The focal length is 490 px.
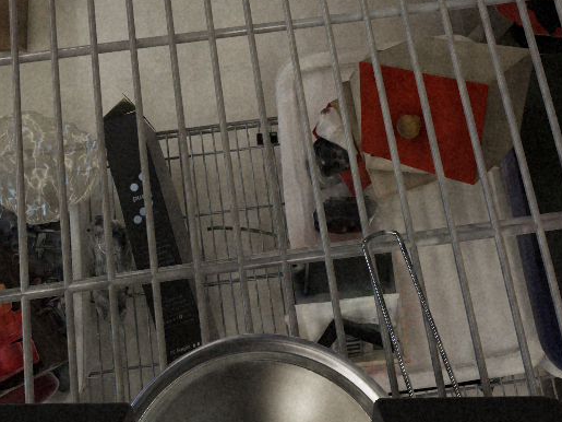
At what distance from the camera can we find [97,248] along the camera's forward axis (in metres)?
0.78

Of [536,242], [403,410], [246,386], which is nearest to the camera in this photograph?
[403,410]

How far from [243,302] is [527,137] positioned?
1.793ft

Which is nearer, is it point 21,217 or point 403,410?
point 403,410

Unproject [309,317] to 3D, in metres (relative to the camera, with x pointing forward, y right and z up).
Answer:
(0.563, 0.031, -0.119)

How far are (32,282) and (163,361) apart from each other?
628 millimetres

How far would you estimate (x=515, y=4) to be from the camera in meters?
0.61

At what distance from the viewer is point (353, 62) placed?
69.5 centimetres

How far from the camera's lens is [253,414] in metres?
0.15

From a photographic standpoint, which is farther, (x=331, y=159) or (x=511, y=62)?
(x=331, y=159)

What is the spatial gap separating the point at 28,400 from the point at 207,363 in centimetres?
11.2

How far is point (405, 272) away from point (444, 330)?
86 mm

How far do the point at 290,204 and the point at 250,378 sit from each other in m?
0.51

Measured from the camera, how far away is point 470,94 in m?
0.39

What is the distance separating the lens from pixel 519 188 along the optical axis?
0.63 m

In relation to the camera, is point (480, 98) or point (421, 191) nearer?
point (480, 98)

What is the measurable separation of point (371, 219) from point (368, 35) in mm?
416

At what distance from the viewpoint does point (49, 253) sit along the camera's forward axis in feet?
2.49

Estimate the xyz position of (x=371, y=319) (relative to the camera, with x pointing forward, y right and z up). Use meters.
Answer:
(0.594, 0.106, -0.128)

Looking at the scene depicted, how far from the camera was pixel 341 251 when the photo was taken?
23.0cm

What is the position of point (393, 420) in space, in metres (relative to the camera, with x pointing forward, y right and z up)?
(0.046, 0.010, -0.019)

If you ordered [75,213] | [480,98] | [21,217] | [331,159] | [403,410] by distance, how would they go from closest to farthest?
[403,410], [21,217], [480,98], [331,159], [75,213]

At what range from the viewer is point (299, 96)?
0.24 m
